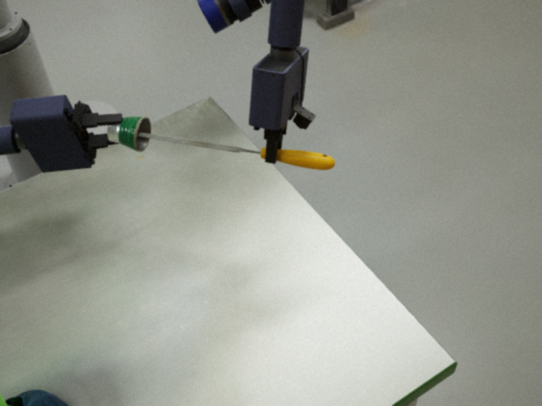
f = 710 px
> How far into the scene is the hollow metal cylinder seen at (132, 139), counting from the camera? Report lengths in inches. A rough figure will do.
44
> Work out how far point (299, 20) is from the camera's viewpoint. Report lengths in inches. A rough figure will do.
39
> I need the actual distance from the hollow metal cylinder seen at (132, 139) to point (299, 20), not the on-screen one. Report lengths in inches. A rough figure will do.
13
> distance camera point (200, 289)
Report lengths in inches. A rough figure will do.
46
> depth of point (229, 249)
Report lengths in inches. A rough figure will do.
48
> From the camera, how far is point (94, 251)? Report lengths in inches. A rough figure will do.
48
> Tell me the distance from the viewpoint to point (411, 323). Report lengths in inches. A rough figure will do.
44
